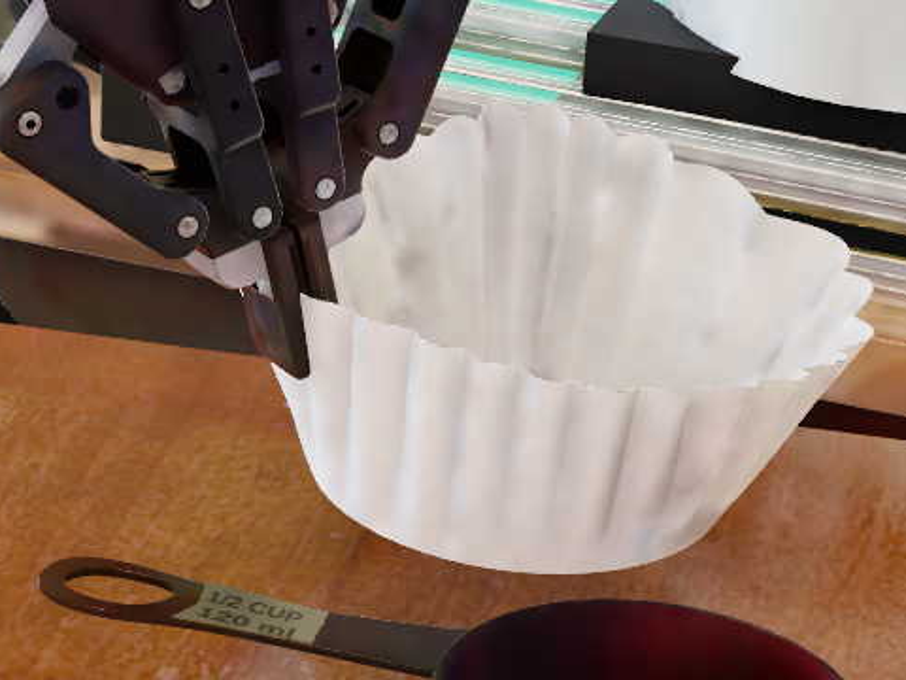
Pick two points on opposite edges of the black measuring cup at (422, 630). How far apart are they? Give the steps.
Real size: about 16.0 cm
Endpoints: (52, 601), (824, 662)
Size in the image = sqrt((824 - 52)^2 + (662 - 601)^2) = 774 px
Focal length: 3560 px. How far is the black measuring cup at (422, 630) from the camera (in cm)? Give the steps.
Depth = focal length * real size / size in the image = 3560 * 16.0 / 774 = 73.6 cm
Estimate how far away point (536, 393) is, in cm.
77.0
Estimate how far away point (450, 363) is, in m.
0.78
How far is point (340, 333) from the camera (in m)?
0.80
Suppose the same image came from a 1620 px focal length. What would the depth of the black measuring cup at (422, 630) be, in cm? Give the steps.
Depth = focal length * real size / size in the image = 1620 * 16.0 / 774 = 33.5 cm
